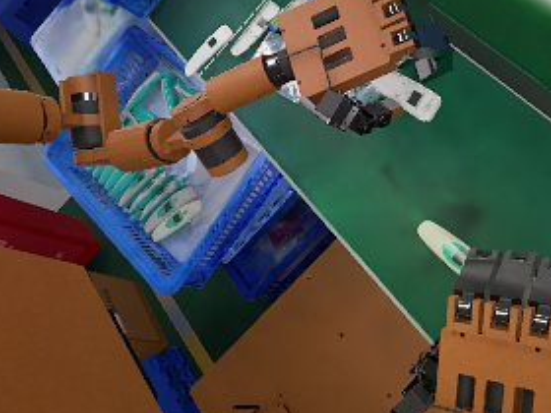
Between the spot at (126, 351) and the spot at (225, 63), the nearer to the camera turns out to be the spot at (126, 351).
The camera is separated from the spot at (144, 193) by 1.418 m.
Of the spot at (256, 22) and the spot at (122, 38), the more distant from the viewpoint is the spot at (122, 38).
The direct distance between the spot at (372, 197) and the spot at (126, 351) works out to 0.439 m.
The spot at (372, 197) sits 0.927 m from the camera.
